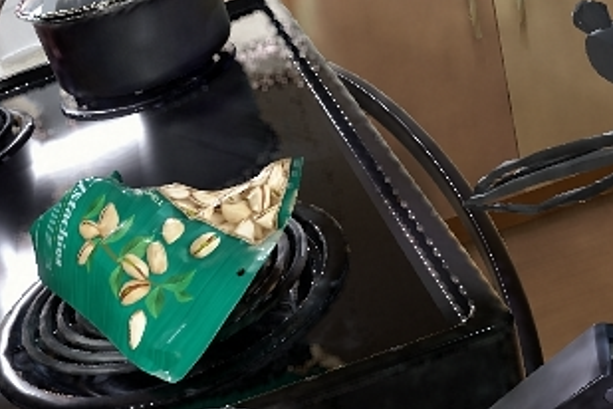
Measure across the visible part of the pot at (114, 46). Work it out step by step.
Physical size ≈ 17.3 cm
Edges: (51, 69), (225, 7)
Apparent size = √((225 − 51)² + (69 − 7)²) = 185 px
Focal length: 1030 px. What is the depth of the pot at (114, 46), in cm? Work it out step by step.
Depth = focal length × physical size ÷ apparent size = 1030 × 17.3 ÷ 185 = 96.3 cm
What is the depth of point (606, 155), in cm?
28.6
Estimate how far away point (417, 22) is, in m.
2.027
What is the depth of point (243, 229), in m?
0.581
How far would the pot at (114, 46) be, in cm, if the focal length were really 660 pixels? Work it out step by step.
Depth = focal length × physical size ÷ apparent size = 660 × 17.3 ÷ 185 = 61.7 cm
